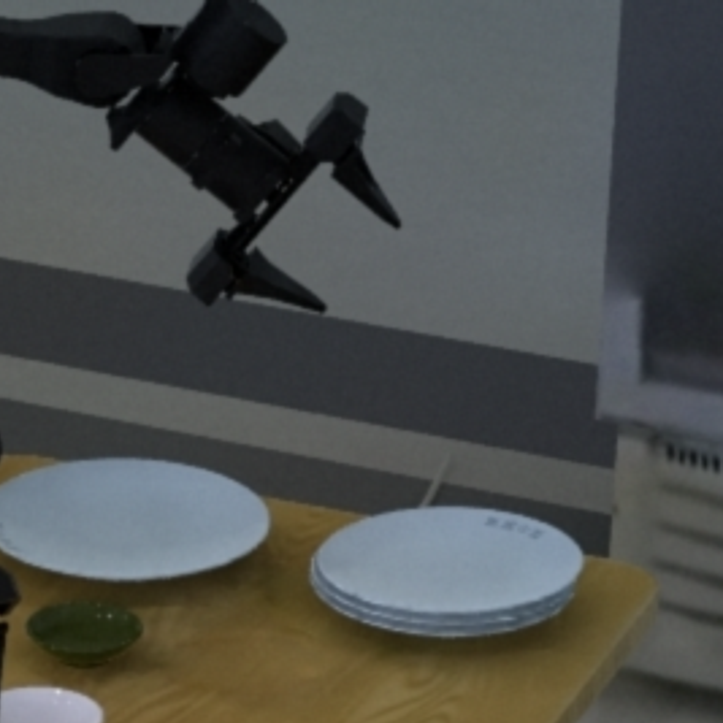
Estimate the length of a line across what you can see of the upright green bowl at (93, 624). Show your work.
Real size ~ 8.6 cm
Edges: (27, 634), (140, 634)
Apparent size = 140 - 27 = 113 px
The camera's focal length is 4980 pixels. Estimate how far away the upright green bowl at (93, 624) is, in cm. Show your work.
Depth = focal length * real size / apparent size = 4980 * 8.6 / 113 = 379.0 cm
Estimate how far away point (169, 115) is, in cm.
373.3
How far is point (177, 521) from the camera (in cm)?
400.0
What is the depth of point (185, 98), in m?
3.736
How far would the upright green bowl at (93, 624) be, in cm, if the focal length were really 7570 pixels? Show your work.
Depth = focal length * real size / apparent size = 7570 * 8.6 / 113 = 576.1 cm
